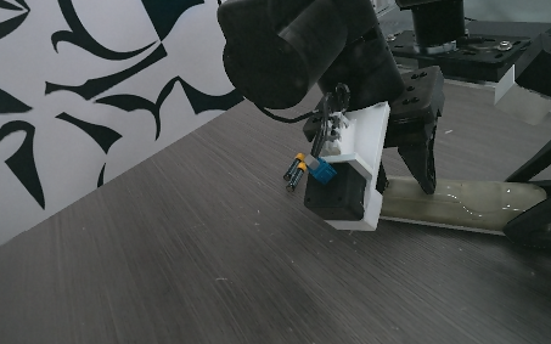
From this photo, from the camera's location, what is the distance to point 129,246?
443 mm

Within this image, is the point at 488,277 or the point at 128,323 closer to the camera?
the point at 488,277

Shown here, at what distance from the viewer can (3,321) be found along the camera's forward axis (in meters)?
0.406

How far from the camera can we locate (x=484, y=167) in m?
0.380

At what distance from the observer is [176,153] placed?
0.593 metres

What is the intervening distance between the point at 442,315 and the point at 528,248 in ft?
0.285

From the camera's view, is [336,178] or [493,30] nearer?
[336,178]

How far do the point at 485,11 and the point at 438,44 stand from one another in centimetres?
21.5

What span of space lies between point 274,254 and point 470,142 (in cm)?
23.9

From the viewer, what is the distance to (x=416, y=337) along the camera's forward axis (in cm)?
27.9

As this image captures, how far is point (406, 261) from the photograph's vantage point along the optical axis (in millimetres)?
325

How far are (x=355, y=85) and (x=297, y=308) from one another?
187mm

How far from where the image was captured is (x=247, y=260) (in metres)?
0.372

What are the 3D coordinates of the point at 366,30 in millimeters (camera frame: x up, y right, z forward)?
(100, 62, 253)

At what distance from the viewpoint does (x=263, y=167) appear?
488mm

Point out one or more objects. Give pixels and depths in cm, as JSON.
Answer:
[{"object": "remote control", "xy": [482, 210], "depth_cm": 32.0}]

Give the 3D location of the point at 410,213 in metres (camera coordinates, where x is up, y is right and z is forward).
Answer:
(-0.033, 0.115, 0.342)

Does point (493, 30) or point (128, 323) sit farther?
point (493, 30)
